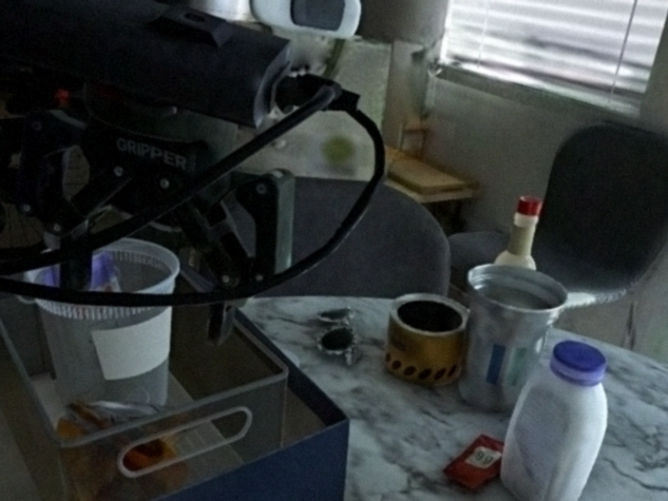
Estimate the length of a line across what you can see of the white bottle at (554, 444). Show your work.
Actual span ≈ 6.8 cm
Opposite edges: (508, 427), (595, 459)
Apparent span = √((595 − 508)² + (459 − 427)²) = 93 px
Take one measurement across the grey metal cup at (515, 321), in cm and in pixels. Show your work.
Actual span ≈ 14.5 cm
Opposite edges: (509, 412), (519, 265)
Apparent span = √((519 − 509)² + (412 − 265)²) = 147 px
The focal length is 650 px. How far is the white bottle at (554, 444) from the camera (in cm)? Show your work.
Distance = focal length × actual span / apparent span = 650 × 6.8 / 93 = 47.5 cm
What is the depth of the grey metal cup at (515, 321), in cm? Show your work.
Distance = focal length × actual span / apparent span = 650 × 14.5 / 147 = 64.1 cm
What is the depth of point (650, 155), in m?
1.639
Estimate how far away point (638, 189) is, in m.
1.675
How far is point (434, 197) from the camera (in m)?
2.154
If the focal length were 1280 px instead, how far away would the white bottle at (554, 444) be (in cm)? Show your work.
Distance = focal length × actual span / apparent span = 1280 × 6.8 / 93 = 93.6 cm
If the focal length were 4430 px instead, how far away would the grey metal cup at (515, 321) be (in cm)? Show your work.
Distance = focal length × actual span / apparent span = 4430 × 14.5 / 147 = 437.0 cm
